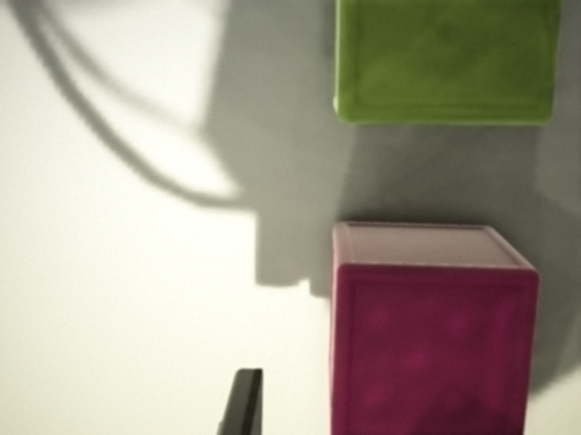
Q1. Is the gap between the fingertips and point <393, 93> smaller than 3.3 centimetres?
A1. No

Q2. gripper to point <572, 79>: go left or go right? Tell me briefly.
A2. Right, judging by the image.

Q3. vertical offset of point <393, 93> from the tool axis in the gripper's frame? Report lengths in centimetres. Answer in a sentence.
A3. Move the gripper 7.0 centimetres up.

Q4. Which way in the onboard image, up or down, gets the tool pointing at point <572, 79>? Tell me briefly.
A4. Up in the wrist-cam view.

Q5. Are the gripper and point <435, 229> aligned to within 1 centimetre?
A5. No

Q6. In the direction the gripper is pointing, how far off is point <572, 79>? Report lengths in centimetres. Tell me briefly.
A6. Close to 6.6 centimetres.

